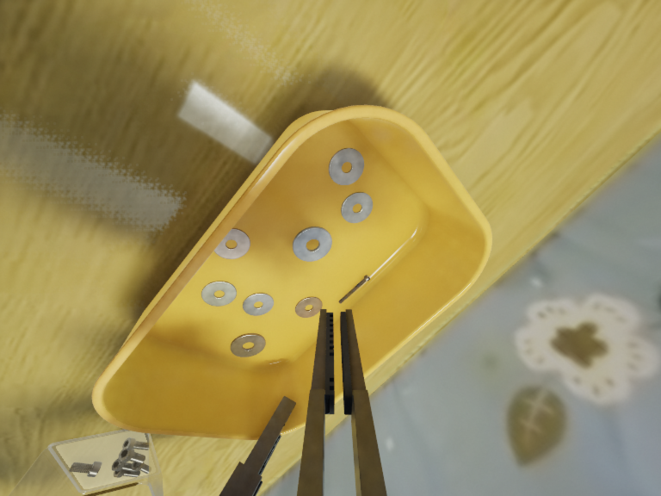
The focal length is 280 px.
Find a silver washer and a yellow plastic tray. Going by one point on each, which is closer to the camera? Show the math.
Silver washer: pixel (342, 177), depth ≈ 18.5 cm
Yellow plastic tray: pixel (195, 394), depth ≈ 21.1 cm
Depths: 18.5 < 21.1
Closer: silver washer
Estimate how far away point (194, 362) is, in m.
0.226
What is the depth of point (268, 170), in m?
0.109
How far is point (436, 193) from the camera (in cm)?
16.8
